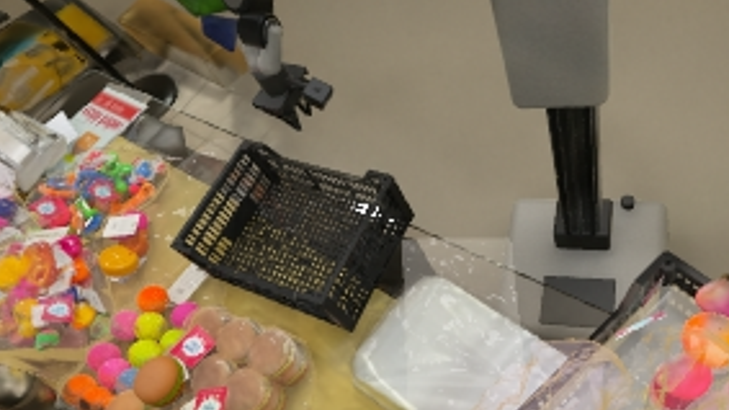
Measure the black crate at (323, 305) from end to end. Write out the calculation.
Physical span ≈ 41.1 cm
Opposite edges: (209, 189), (388, 260)
Apparent span = √((388 − 209)² + (260 − 189)²) = 193 px
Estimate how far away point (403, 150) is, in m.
2.295
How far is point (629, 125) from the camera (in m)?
2.061
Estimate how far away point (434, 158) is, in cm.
223.2
